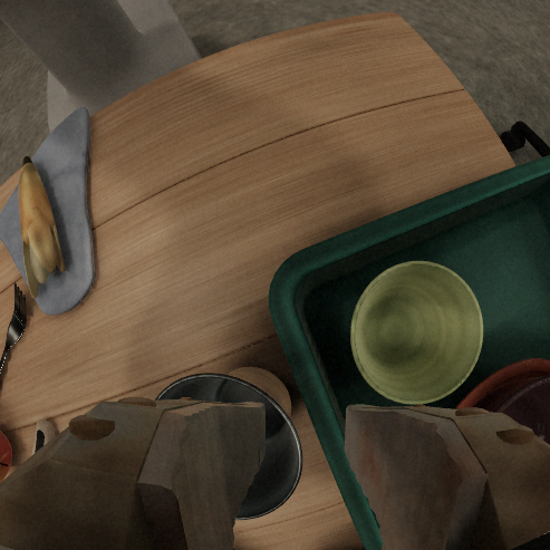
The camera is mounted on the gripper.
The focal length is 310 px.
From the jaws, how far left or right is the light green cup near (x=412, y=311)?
Right: 8.3 centimetres.

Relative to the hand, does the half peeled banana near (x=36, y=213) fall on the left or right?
Left.

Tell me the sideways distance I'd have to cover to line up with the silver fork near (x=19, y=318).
Left: 29.7 centimetres.

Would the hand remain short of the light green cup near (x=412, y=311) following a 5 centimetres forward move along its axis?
Yes.

